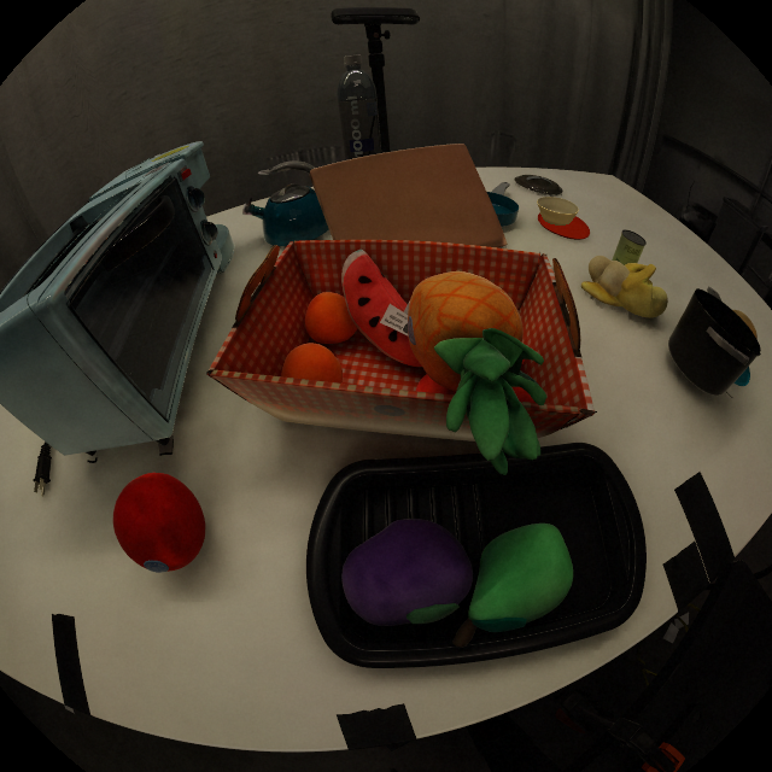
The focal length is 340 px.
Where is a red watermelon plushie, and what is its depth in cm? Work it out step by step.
Pixel: (376, 296)
Endpoints: (359, 330), (401, 298)
Apparent size = sqrt((401 - 359)^2 + (330 - 298)^2) = 53 px
True size ≈ 5.0 cm
Depth = focal length * true size / apparent size = 340 * 5.0 / 53 = 32.1 cm
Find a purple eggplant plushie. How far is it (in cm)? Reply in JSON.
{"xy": [411, 550], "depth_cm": 17.6}
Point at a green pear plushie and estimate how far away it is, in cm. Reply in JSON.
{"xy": [528, 589], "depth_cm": 16.0}
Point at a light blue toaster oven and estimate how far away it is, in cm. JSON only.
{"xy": [87, 381], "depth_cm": 19.1}
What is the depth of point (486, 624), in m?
0.160
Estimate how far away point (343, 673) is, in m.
0.179
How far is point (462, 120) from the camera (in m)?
1.005
